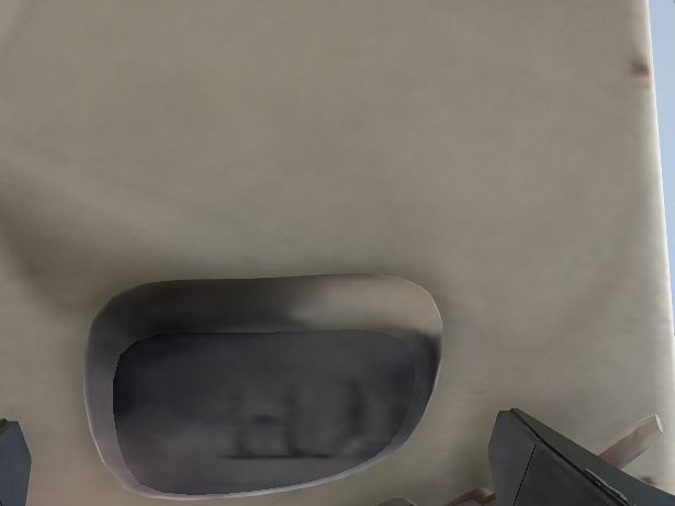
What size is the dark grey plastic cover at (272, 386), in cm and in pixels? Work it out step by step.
True size ≈ 5.6 cm
Endpoints: (83, 393), (437, 380)
Apparent size = √((437 - 83)² + (393 - 380)²) = 354 px
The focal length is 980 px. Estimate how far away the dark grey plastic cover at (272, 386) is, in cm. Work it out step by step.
Distance = focal length × true size / apparent size = 980 × 5.6 / 354 = 15.5 cm
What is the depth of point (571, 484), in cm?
11.5
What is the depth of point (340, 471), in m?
0.164
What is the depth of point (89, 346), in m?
0.151
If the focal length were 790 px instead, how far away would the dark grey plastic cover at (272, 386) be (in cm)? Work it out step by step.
Distance = focal length × true size / apparent size = 790 × 5.6 / 354 = 12.5 cm
